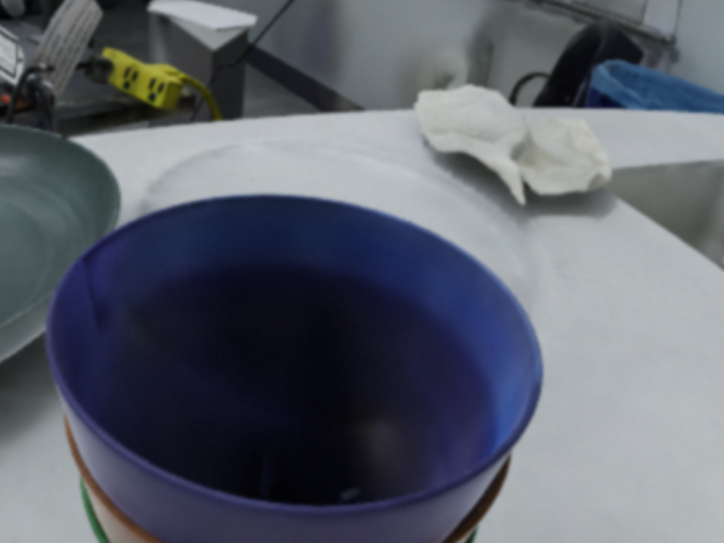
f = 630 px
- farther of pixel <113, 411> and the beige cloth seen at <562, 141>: The beige cloth seen at <562, 141>.
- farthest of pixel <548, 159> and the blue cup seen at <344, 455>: Pixel <548, 159>.
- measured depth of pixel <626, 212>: 18.1 inches.
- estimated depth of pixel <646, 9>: 63.1 inches.
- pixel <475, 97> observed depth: 20.5 inches.
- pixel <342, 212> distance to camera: 5.1 inches.
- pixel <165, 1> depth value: 63.9 inches.
